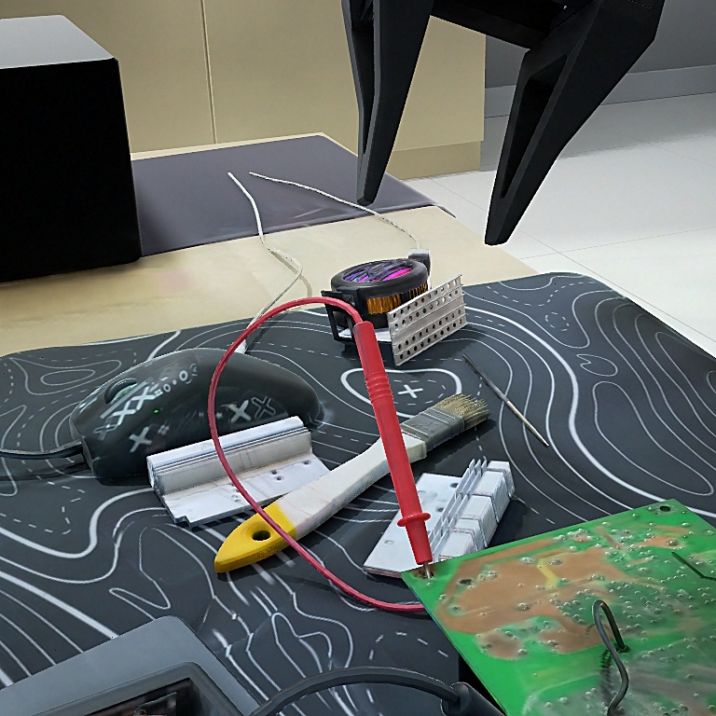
Between the red multimeter probe at (401, 473) and the white usb cable at (261, 311), what's closest to the camera?
red multimeter probe
I'd like to know the distance between the white usb cable at (261, 311) and the silver perforated heatsink at (446, 307). Use inches. Just the number.
4.6
How long would a straight line from the spot at (227, 6) to the red multimeter probe at (401, 473) be? Use inches. Just the number.
70.4
Let me know the depth of the silver perforated heatsink at (446, 307). Use inches. Just the number.
24.5
